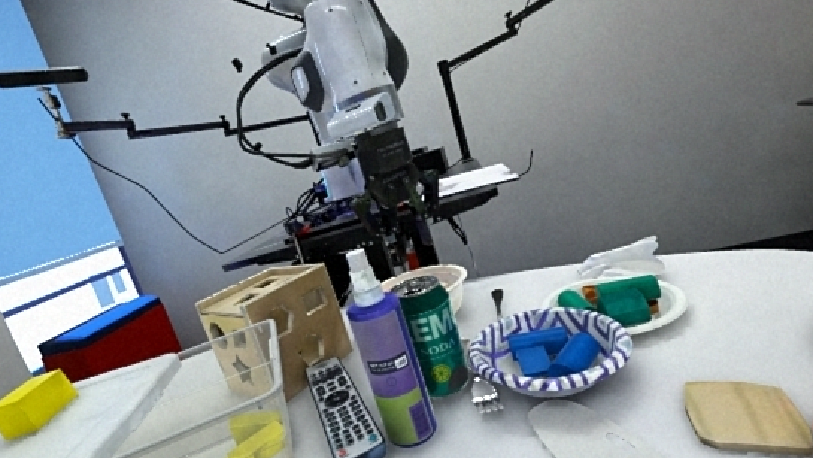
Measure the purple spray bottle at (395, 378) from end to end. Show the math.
Physical size: about 14.1 cm
Edge pixels: (371, 304), (418, 446)
Size in pixels = sqrt((418 - 371)^2 + (446 - 304)^2) = 150 px
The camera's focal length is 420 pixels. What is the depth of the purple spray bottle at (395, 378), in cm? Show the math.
Distance = focal length * physical size / size in pixels = 420 * 14.1 / 150 = 39.5 cm
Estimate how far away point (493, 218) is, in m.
2.20
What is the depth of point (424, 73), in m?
2.10
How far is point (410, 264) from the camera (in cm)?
86.3
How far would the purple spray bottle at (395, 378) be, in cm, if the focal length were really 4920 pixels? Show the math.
Distance = focal length * physical size / size in pixels = 4920 * 14.1 / 150 = 462.5 cm
